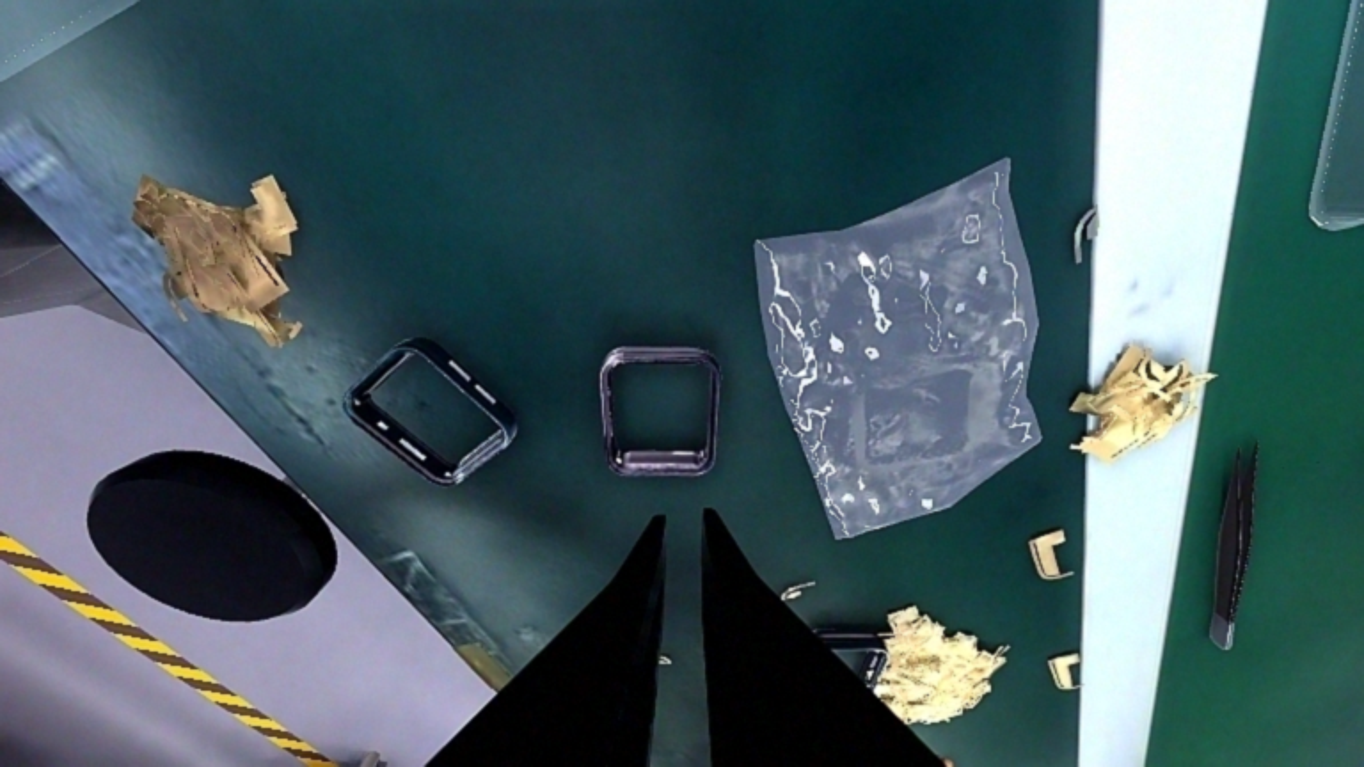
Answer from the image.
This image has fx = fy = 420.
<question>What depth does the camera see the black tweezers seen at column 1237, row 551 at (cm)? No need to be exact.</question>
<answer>Around 18 cm.</answer>
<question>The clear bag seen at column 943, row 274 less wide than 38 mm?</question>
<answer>No.</answer>
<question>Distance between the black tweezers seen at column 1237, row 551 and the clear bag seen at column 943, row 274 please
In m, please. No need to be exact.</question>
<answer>Around 0.20 m.</answer>
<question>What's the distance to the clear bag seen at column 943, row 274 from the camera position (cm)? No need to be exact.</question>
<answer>Around 14 cm.</answer>
